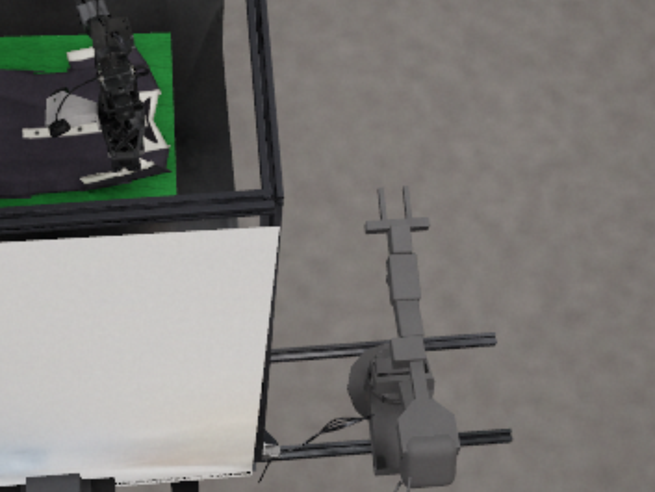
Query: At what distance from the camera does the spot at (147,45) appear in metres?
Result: 2.44
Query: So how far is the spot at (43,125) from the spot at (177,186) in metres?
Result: 0.26
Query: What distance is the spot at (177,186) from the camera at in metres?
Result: 2.42
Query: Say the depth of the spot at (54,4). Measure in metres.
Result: 2.54
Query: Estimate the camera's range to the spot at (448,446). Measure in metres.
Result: 1.93
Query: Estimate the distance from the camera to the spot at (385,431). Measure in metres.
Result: 2.20
